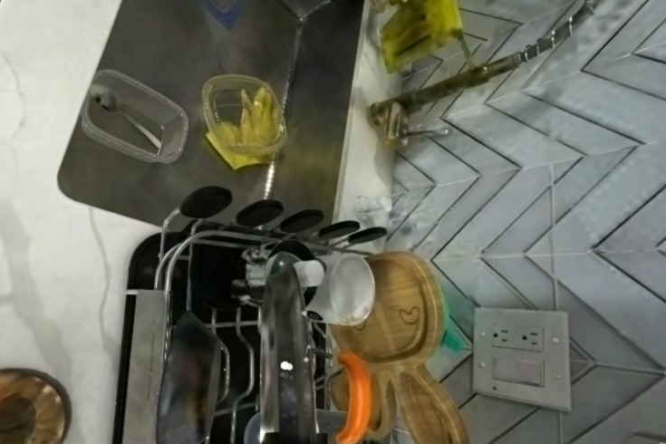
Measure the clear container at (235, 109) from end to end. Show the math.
Actual span ≈ 17.2 cm
Edges: (233, 74), (253, 154)
Span in pixels = √((253 - 233)² + (154 - 74)²) = 82 px
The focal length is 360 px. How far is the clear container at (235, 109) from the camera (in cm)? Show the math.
Depth = focal length × actual span / span in pixels = 360 × 17.2 / 82 = 75.5 cm
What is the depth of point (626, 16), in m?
0.54
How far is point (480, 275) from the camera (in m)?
0.58
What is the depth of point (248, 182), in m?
0.79
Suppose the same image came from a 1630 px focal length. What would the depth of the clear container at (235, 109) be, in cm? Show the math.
Depth = focal length × actual span / span in pixels = 1630 × 17.2 / 82 = 341.9 cm
